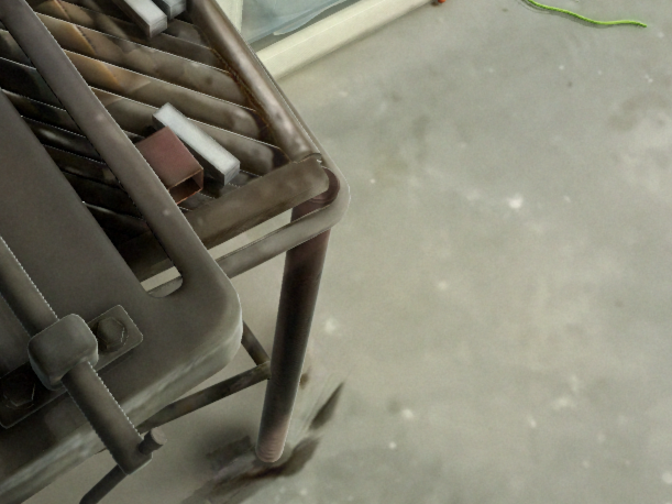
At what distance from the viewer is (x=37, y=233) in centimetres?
59.7

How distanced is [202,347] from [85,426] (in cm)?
7.2

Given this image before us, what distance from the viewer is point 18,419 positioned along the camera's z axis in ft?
1.800

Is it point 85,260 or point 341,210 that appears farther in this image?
point 341,210

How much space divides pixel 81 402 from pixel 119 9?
0.303 meters

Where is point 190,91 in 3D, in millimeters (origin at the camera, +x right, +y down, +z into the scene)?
(-92, -101, 710)

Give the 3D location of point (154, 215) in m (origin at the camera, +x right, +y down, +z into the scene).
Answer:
(-0.099, -0.020, 0.614)

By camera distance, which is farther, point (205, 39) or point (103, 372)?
point (205, 39)

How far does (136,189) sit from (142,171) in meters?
0.012

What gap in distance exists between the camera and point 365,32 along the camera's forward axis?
1.442 meters

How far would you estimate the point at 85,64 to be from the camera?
709mm

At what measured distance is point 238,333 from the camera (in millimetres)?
614

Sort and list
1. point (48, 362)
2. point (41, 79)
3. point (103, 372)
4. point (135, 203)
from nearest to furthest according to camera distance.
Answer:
1. point (48, 362)
2. point (103, 372)
3. point (135, 203)
4. point (41, 79)

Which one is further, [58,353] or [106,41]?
[106,41]

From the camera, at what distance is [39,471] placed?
559 millimetres

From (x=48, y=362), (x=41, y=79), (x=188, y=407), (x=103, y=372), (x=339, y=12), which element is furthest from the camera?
(x=339, y=12)

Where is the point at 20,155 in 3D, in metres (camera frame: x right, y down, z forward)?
(-0.172, -0.053, 0.613)

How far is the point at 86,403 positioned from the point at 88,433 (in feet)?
0.116

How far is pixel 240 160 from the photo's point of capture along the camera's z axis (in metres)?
0.691

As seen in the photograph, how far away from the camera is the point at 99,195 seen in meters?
0.666

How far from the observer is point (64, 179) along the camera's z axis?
61.2cm

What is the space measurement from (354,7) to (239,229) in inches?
30.79

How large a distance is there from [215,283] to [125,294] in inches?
1.87
